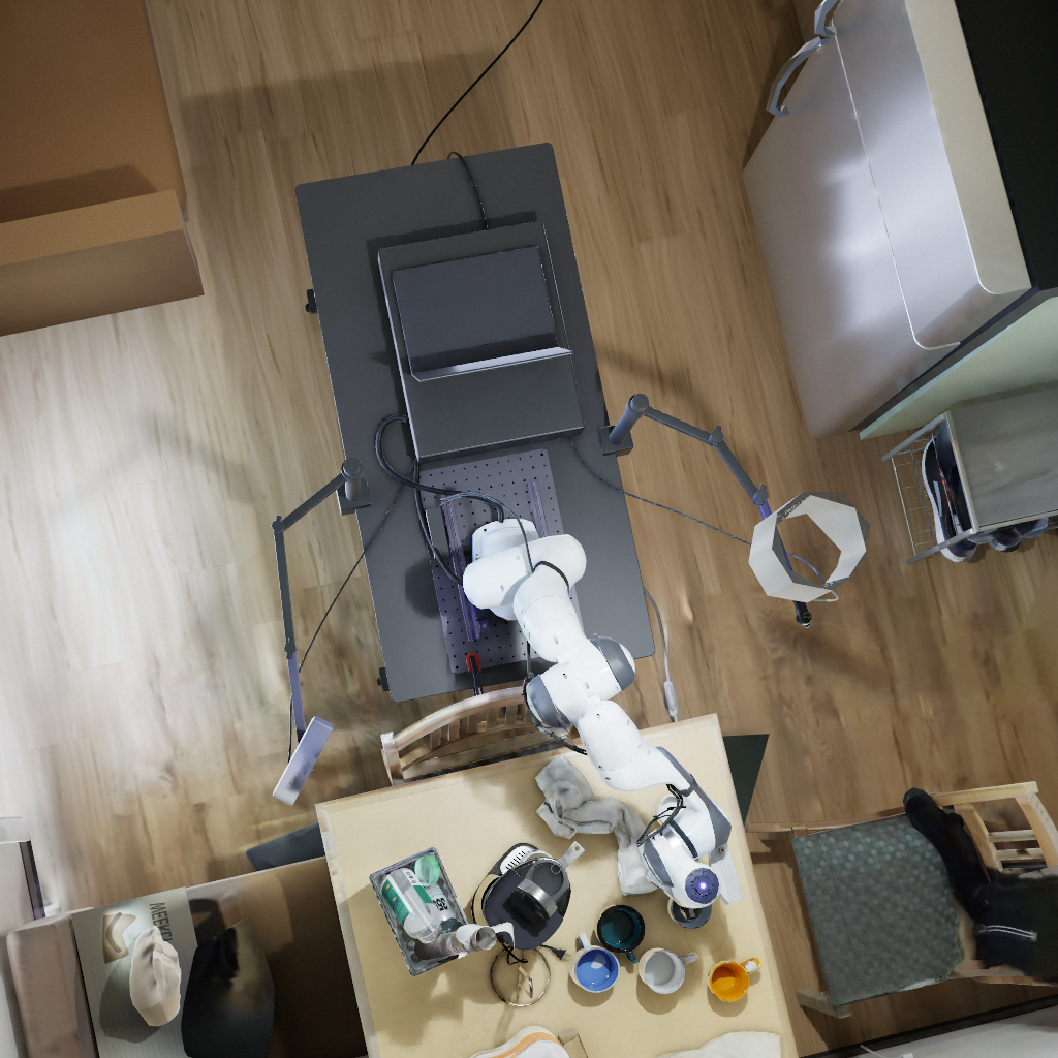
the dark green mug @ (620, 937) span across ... 0.4 ft
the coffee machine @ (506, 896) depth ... 14.0 ft
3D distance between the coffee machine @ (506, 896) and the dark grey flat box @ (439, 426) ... 3.4 ft
